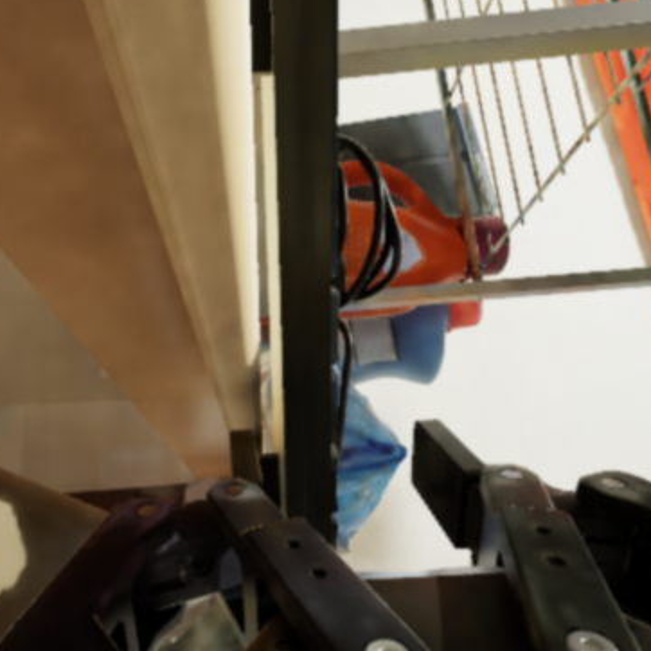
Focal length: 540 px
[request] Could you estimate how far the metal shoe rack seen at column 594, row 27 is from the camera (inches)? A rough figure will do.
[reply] 12 in, roughly.
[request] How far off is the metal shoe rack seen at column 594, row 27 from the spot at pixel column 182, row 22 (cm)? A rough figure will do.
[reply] Close to 30 cm.
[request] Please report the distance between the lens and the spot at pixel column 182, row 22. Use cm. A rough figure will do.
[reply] Estimated at 6 cm.
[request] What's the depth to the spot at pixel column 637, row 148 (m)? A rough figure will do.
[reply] 1.14 m.
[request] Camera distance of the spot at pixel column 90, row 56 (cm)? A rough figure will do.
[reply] Looks like 13 cm.
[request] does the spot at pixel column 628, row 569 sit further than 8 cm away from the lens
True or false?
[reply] true
